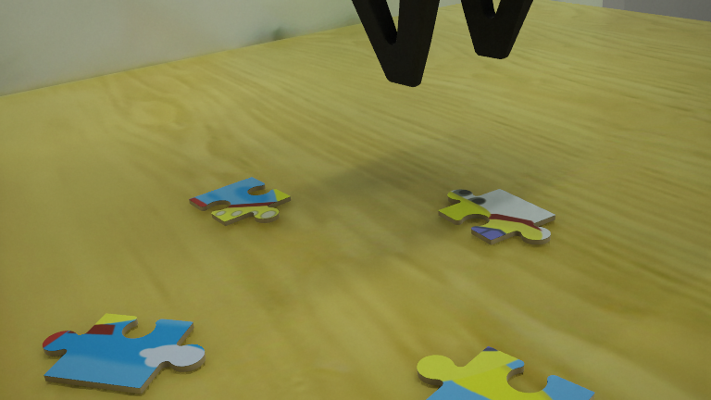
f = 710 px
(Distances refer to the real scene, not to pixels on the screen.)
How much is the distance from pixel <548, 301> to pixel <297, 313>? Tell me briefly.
7.5 centimeters

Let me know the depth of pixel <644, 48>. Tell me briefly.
Depth: 46.0 centimeters.

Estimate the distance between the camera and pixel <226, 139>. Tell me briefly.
About 36.5 centimeters.

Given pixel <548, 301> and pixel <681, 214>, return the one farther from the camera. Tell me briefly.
Pixel <681, 214>, I'd say.

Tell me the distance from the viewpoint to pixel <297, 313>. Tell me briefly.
Pixel <297, 313> sits about 21.5 centimeters away.

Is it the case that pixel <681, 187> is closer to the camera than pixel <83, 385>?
no

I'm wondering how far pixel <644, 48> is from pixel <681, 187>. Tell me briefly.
My estimate is 22.0 centimeters.

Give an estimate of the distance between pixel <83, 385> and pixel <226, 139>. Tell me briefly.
It's about 19.3 centimeters.

